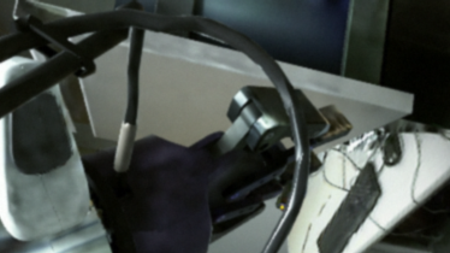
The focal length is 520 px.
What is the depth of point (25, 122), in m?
0.201
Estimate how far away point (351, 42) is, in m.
0.435
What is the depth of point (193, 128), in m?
0.580
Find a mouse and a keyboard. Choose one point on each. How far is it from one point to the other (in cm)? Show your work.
Mouse: at (392, 143), depth ≈ 147.8 cm
Keyboard: at (355, 198), depth ≈ 168.5 cm
Gap in the image plane ≈ 17.7 cm
Depth gap = 168.5 - 147.8 = 20.7 cm
Distance = √(gap in the image plane² + depth gap²) = √(17.7² + 20.7²) = 27.2 cm
